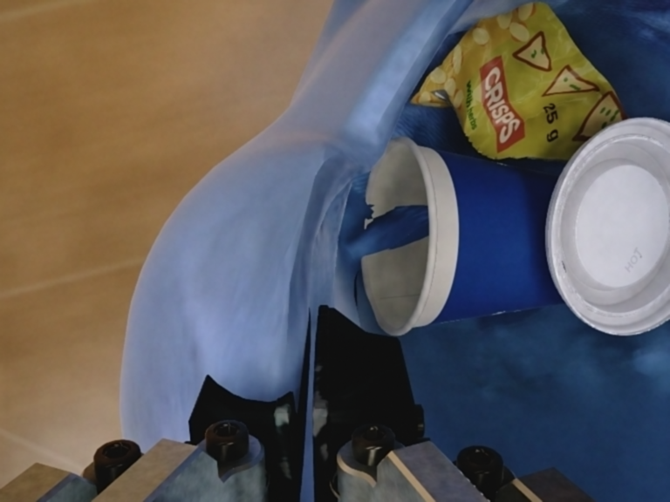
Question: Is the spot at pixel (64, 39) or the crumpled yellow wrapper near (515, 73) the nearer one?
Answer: crumpled yellow wrapper near (515, 73)

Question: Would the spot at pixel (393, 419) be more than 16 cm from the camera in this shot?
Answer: no

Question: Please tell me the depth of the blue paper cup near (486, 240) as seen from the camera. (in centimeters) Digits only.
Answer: 28.0

